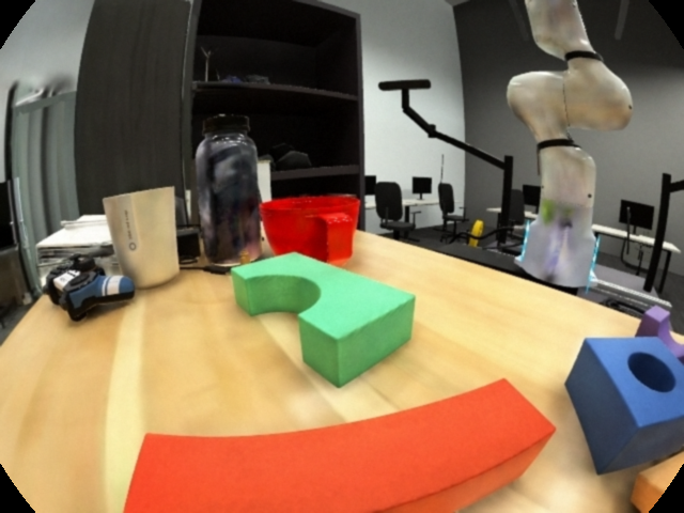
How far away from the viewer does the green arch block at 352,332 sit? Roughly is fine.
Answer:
The camera is 15 cm from the green arch block at 352,332.
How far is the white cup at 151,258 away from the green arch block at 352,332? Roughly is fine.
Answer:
My estimate is 26 cm.
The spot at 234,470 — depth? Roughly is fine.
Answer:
Depth: 6 cm.
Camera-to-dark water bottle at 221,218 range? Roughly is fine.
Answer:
Around 33 cm.
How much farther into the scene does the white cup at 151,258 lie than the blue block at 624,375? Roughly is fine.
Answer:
19 cm.
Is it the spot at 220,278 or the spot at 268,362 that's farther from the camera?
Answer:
The spot at 220,278, by depth.
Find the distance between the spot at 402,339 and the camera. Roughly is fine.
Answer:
Roughly 19 cm from the viewpoint.
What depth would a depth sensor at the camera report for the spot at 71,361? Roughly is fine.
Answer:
Close to 13 cm.
